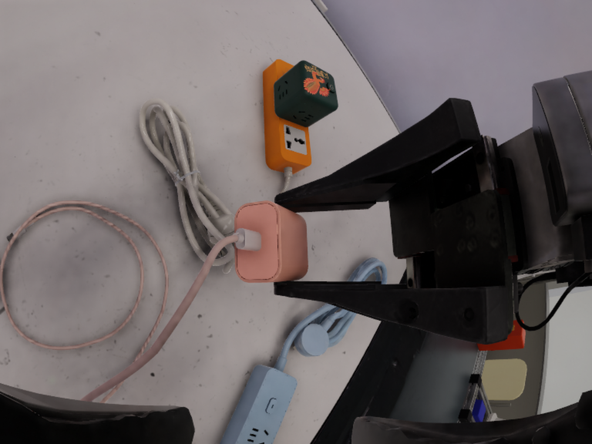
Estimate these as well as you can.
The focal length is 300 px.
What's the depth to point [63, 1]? About 0.215 m
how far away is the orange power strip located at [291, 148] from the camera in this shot About 0.358 m
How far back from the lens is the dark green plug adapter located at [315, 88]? About 0.320 m
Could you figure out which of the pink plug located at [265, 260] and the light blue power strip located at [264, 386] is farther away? The light blue power strip
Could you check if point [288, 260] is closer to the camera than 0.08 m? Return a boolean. False
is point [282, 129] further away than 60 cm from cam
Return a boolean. False
